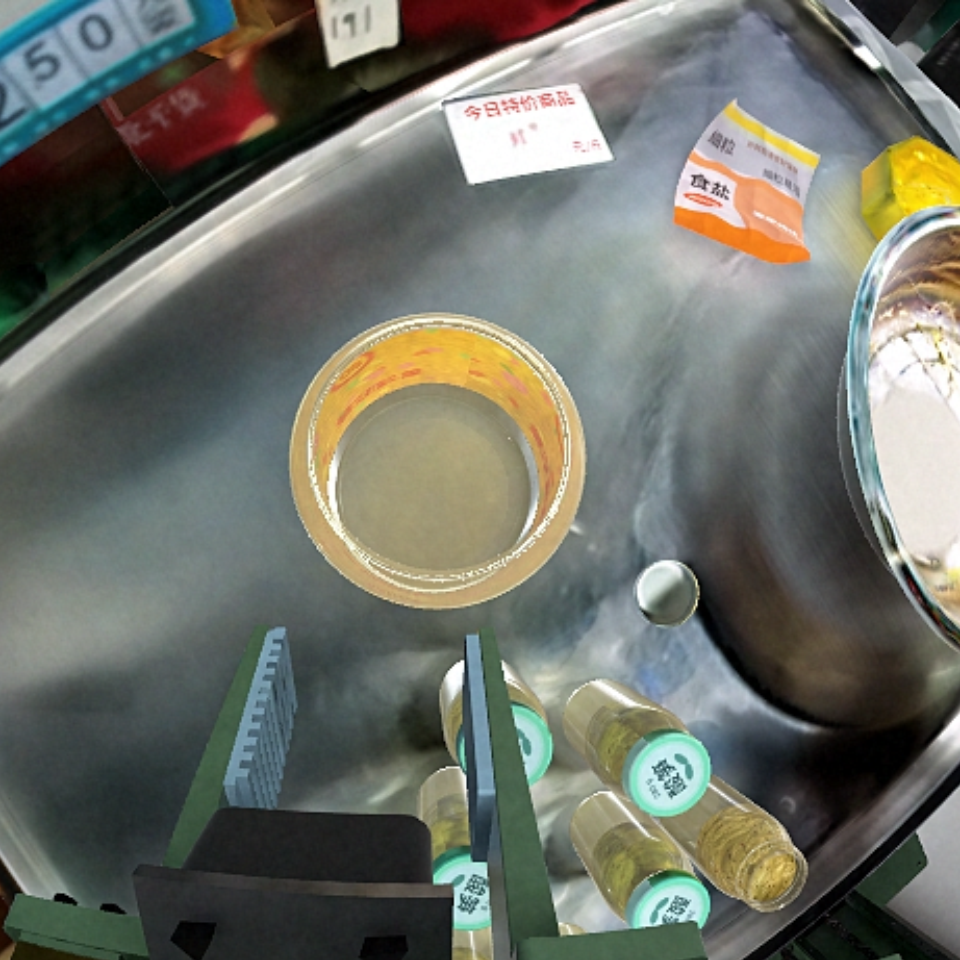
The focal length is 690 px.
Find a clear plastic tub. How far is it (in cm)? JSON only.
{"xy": [434, 490], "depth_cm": 51.8}
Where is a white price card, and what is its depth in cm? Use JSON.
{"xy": [557, 119], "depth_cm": 55.0}
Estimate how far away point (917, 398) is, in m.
0.529
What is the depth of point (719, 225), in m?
0.508
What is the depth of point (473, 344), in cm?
37.6
